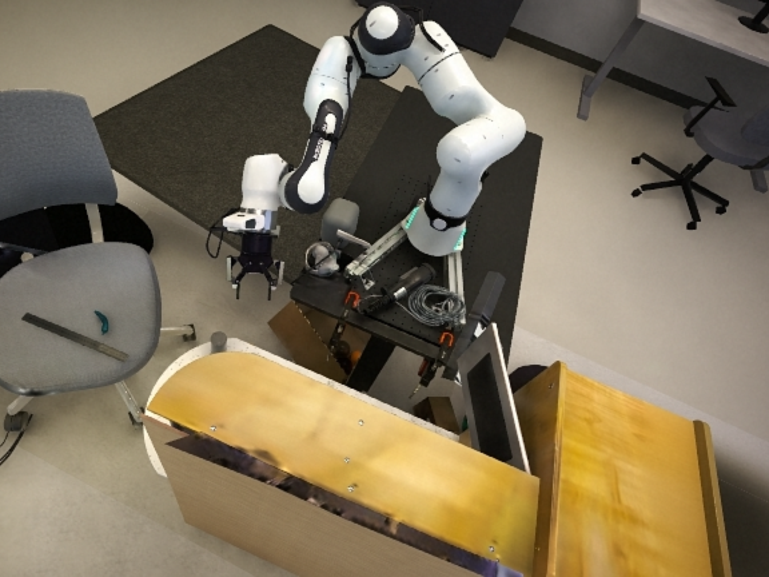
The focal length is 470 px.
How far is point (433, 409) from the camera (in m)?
1.758
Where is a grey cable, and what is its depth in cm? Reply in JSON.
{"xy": [438, 321], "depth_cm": 123.1}
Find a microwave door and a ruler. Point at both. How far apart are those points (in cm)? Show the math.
Microwave door: pixel (486, 385), depth: about 94.3 cm
Ruler: pixel (44, 325), depth: about 131.2 cm
Offset in the image plane: about 111.0 cm
Depth offset = 131.2 - 94.3 = 36.9 cm
Straight-line distance = sqrt(offset in the image plane^2 + depth offset^2) = sqrt(111.0^2 + 36.9^2) = 117.0 cm
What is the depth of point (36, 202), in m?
1.443
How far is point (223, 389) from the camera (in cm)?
76.2
